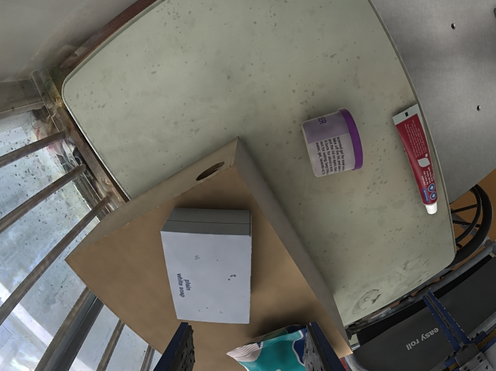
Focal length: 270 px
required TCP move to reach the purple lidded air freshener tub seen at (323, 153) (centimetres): right: 7, up: 11 and forward: 10
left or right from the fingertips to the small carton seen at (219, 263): left
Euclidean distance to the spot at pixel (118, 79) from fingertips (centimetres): 28
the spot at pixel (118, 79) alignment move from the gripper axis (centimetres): left: 14 and up: 20
